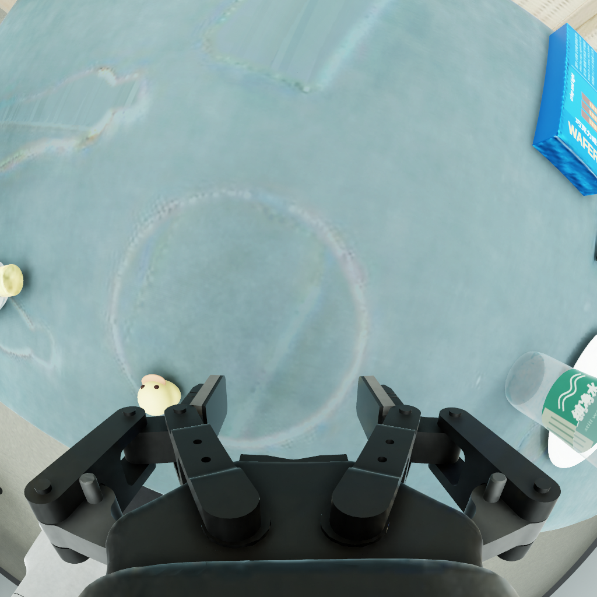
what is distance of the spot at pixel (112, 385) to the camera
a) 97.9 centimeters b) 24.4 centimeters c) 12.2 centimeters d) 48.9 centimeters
b

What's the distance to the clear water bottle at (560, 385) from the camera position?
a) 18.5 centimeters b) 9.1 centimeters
a

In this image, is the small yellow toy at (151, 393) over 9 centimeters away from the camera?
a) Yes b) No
a

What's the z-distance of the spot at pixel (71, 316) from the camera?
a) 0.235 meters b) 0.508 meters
a

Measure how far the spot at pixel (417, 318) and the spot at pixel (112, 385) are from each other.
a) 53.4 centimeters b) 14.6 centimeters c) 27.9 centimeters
c

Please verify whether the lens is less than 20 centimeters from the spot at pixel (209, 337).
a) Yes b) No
b

